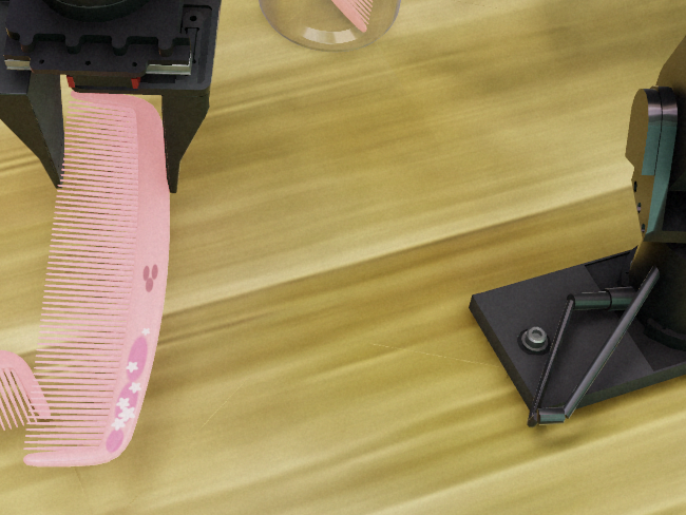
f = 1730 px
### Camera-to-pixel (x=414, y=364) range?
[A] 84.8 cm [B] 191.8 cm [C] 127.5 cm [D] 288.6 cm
[A] 84.8 cm

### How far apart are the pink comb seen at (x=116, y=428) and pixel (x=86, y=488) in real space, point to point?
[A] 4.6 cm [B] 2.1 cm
[A] 4.6 cm

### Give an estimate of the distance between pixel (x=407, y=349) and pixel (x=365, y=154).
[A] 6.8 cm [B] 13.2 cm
[B] 13.2 cm

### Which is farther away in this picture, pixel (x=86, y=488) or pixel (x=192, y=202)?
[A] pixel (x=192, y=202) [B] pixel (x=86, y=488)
[A] pixel (x=192, y=202)

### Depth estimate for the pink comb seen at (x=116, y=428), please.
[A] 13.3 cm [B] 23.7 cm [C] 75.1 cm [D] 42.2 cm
[C] 75.1 cm

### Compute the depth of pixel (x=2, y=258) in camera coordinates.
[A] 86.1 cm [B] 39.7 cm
[A] 86.1 cm

